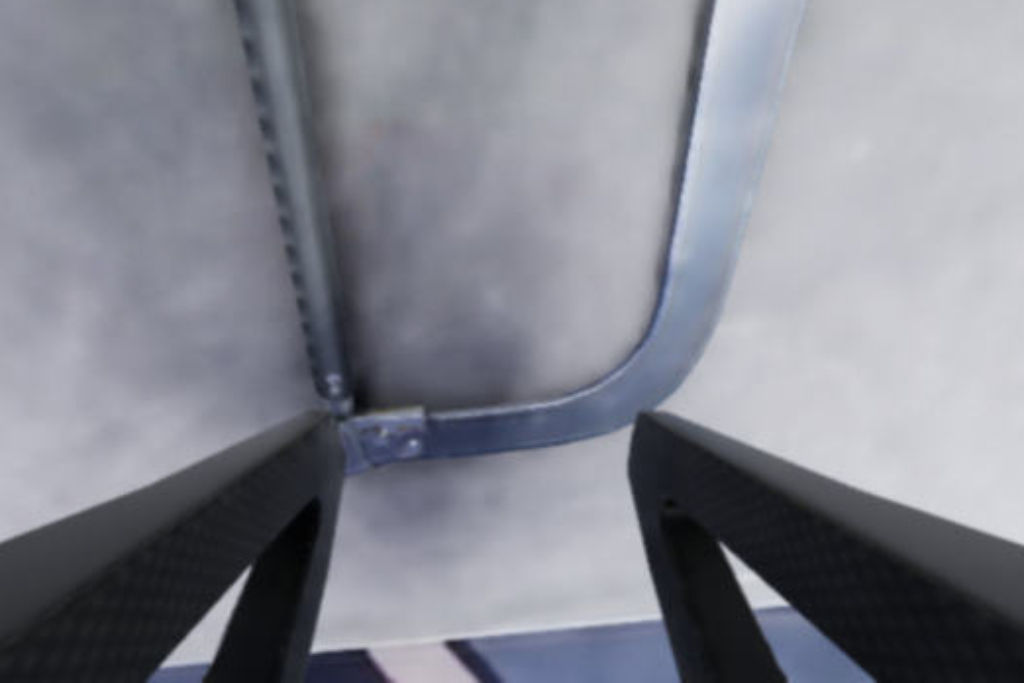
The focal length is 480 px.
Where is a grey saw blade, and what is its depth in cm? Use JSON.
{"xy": [297, 167], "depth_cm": 9.6}
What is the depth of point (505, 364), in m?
0.129
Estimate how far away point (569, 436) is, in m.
0.136
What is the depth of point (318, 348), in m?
0.117
